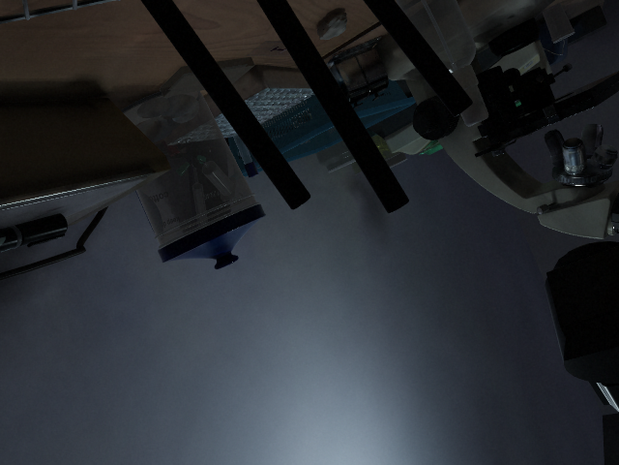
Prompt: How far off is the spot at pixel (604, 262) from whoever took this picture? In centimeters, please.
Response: 47.6 cm

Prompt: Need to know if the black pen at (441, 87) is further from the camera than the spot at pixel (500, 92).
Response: no

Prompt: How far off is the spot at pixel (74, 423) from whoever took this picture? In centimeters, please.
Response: 53.4 cm

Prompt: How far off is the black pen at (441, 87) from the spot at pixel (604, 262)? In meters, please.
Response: 0.384 m

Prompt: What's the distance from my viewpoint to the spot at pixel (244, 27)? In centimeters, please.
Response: 42.4 cm

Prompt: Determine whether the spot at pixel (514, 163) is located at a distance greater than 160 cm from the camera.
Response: no

